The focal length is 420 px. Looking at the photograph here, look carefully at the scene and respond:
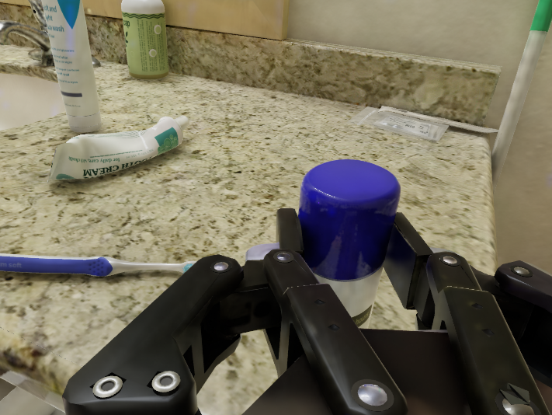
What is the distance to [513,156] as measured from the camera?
0.612m

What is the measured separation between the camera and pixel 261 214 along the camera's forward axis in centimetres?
35.9

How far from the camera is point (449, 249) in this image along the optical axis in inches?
13.11

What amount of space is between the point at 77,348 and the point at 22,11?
2.775 feet

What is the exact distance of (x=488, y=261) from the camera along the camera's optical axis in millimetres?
323

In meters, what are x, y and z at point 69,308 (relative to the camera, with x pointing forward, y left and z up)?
(0.253, 0.127, -0.062)

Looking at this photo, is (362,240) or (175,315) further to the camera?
(362,240)

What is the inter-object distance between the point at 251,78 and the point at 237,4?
0.366ft

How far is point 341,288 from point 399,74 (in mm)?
519

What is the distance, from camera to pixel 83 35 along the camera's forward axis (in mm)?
438

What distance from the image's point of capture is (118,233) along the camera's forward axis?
322mm

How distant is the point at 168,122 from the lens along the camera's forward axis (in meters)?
0.445

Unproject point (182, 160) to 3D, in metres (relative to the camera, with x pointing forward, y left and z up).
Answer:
(0.440, 0.100, 0.050)

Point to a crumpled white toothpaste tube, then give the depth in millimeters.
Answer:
[116, 151], 396 millimeters

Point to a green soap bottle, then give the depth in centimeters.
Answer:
(141, 61), 67.7 centimeters

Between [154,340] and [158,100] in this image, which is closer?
[154,340]

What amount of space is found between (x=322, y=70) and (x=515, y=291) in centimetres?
57.2

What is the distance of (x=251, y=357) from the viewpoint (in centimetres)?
23.1

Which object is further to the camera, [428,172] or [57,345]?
[428,172]
